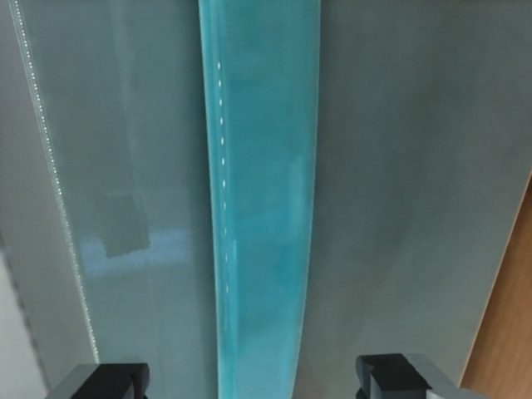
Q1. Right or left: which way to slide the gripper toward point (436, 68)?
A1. Right

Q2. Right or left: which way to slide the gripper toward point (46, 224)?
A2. Left

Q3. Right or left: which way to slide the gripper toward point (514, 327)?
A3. Right

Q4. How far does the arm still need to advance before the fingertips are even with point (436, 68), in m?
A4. Approximately 0.030 m

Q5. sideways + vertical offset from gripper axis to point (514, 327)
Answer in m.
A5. Right by 0.137 m / down by 0.028 m

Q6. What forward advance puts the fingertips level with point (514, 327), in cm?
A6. Approximately 10.1 cm

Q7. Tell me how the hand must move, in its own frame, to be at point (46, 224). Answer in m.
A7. Left by 0.102 m / up by 0.027 m / forward by 0.098 m

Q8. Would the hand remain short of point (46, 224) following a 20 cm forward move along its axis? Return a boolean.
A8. False

